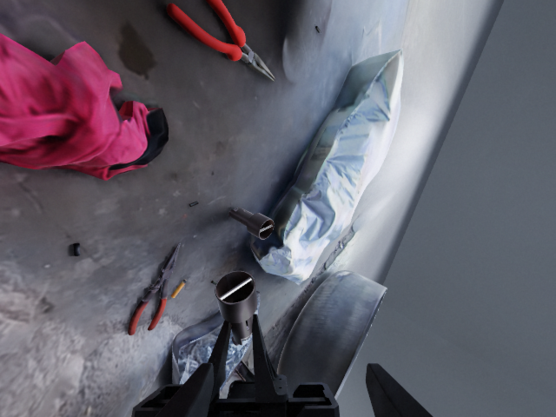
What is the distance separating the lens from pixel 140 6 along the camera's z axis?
0.236 metres

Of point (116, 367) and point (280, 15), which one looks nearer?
point (116, 367)

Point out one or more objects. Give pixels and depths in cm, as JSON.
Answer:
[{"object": "red-handled needle-nose pliers", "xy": [168, 269], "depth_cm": 37.4}, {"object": "red pliers", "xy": [224, 16], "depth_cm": 29.3}, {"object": "white sack", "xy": [295, 246], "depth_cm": 50.8}, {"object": "pink rag", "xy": [36, 102], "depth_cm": 16.2}]

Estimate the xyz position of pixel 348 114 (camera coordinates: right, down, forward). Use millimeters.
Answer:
(188, -250, 572)

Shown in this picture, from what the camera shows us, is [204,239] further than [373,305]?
No

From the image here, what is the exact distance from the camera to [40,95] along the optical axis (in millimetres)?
165

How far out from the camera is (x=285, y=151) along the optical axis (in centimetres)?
52.8

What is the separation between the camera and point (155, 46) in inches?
10.18

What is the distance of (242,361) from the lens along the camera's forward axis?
73.3cm

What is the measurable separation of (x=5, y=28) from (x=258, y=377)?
37.1 centimetres

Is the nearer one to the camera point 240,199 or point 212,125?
point 212,125

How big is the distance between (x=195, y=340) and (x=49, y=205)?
1.120 feet

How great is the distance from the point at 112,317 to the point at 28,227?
18.2 cm

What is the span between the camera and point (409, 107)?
4.417 feet

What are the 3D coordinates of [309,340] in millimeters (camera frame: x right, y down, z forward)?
(117, 489, 795)

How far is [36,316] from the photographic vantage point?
0.842 feet

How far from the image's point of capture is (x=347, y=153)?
1.817 feet

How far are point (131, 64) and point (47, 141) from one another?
0.128 metres
